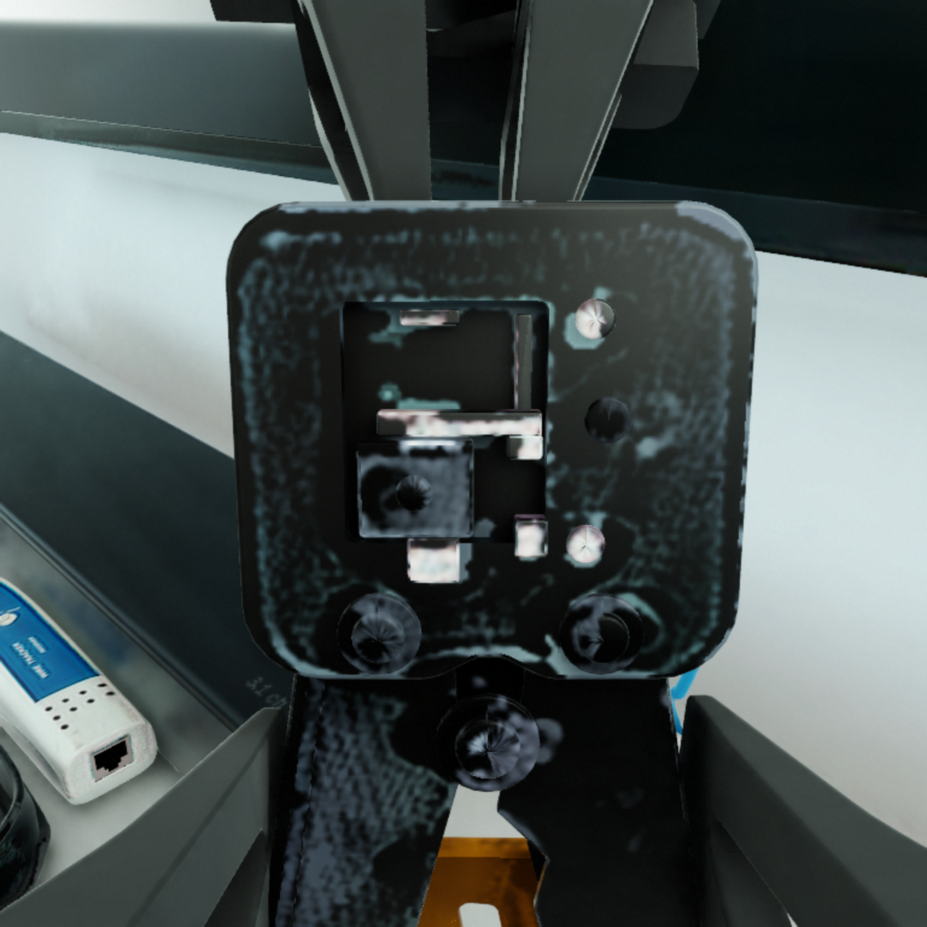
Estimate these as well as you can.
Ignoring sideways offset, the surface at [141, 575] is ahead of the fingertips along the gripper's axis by twenty-two centimetres.
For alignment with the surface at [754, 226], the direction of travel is right.
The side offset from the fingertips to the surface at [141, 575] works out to fourteen centimetres to the left.
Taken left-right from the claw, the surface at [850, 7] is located twelve centimetres to the right.
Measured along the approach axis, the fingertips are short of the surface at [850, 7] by twenty-three centimetres.
